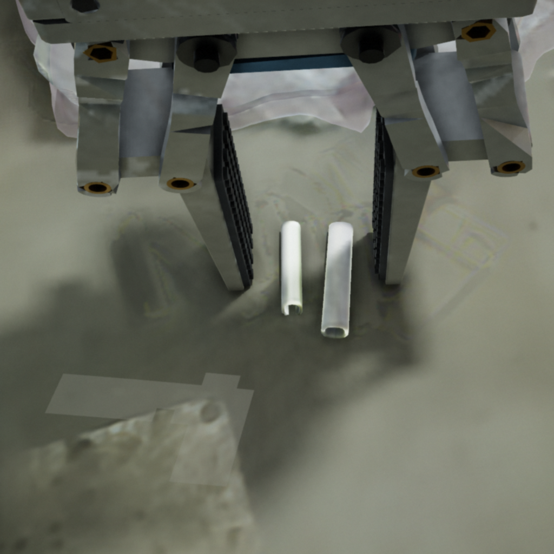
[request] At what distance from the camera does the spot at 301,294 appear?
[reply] 309 mm
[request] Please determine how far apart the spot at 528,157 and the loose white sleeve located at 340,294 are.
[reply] 90 mm
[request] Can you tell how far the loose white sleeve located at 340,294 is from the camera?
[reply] 307 mm
